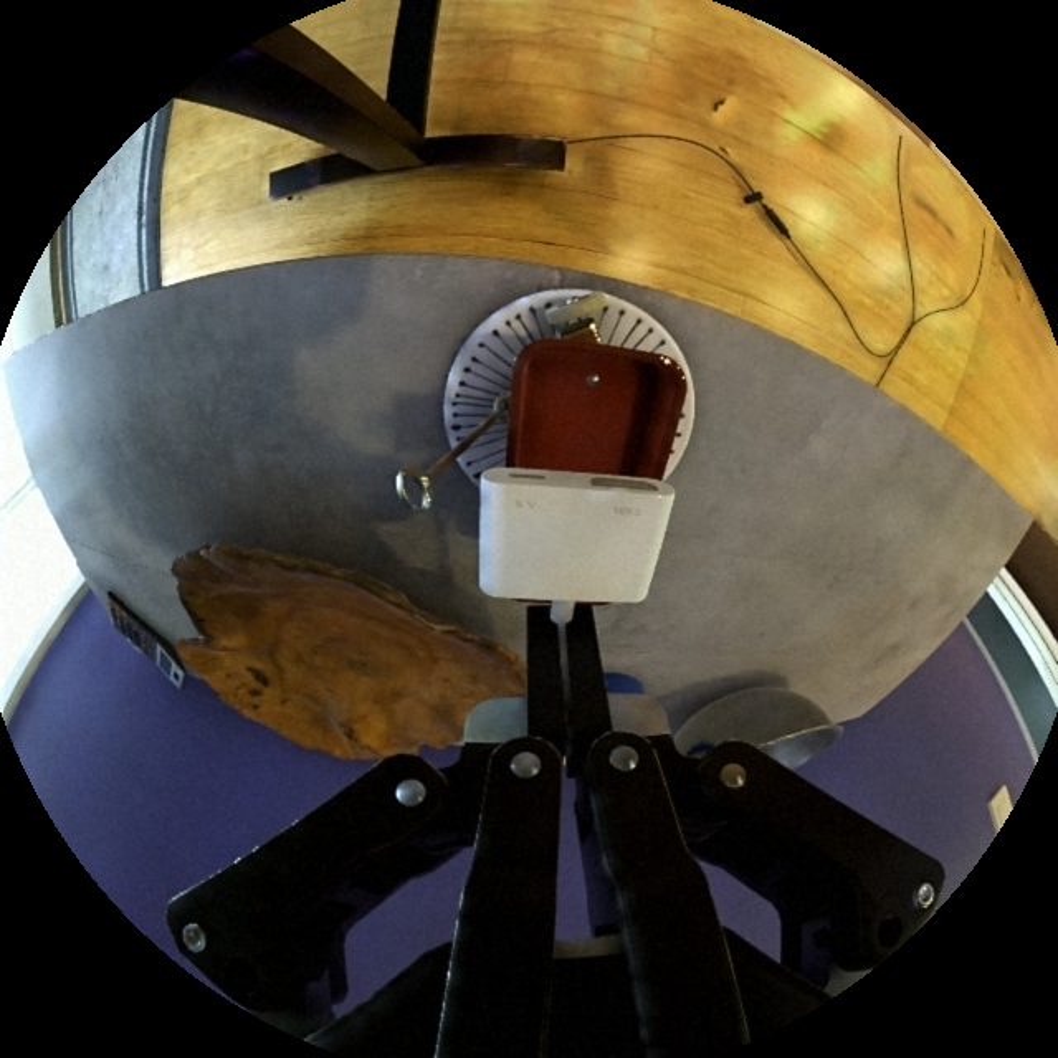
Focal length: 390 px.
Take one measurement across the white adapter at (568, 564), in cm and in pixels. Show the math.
True size ≈ 3.6 cm
Edge pixels: (479, 557), (652, 571)
Size in pixels = √((652 - 479)² + (571 - 557)²) = 174 px
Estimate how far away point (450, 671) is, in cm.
24.5
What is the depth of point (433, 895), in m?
0.26
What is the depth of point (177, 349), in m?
0.12
